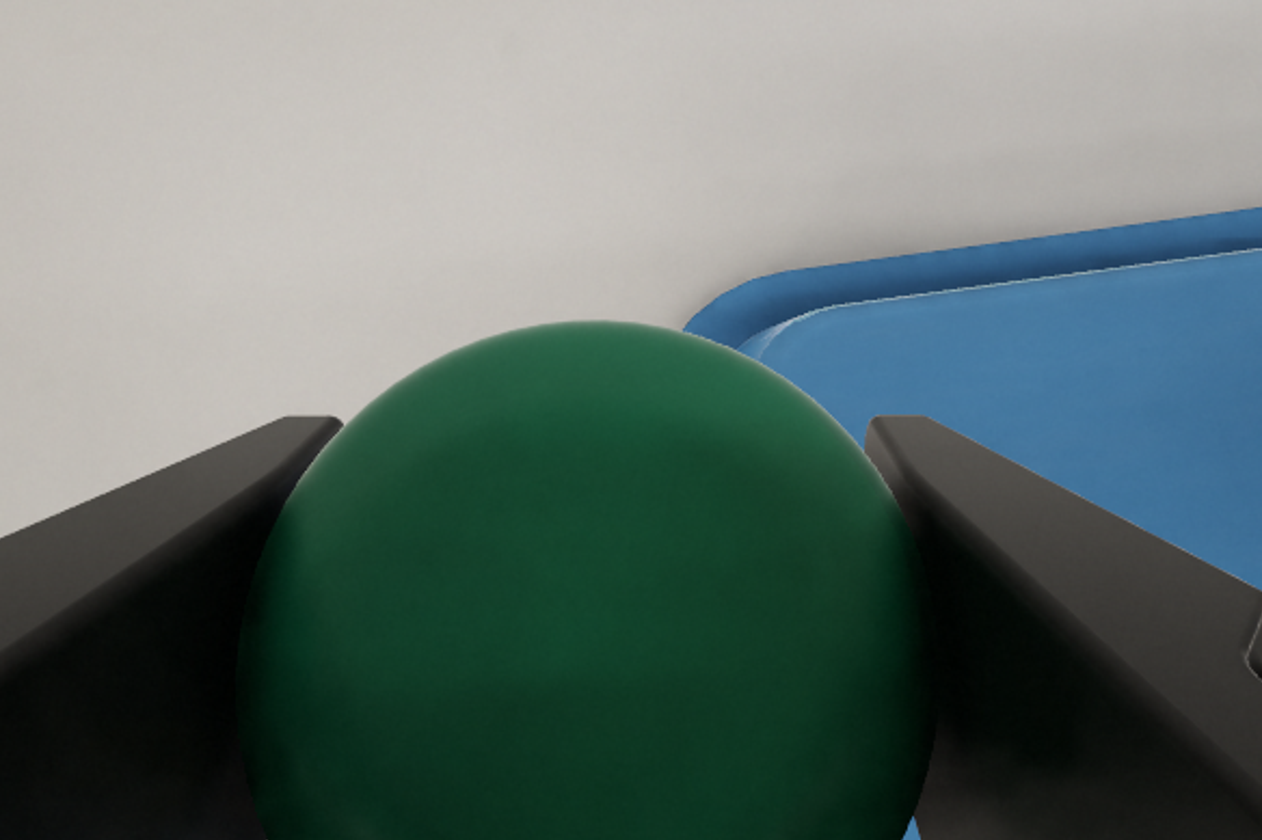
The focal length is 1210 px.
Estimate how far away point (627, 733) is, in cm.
6.2
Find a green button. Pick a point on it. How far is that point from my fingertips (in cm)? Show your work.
Where the fingertips would meet: pixel (585, 486), depth ≈ 8.9 cm
Green button: pixel (573, 728), depth ≈ 6.2 cm
Ahead = object depth - fingertip depth = 6.2 - 8.9 = -2.7 cm
Right of the fingertips ≈ 0.1 cm
Down from the fingertips ≈ 0.9 cm
Straight-line distance = √(ahead² + right² + down²) = √((-2.7)² + 0.1² + 0.9²) = 2.8 cm
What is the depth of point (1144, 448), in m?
0.23
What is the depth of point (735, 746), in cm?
6.2
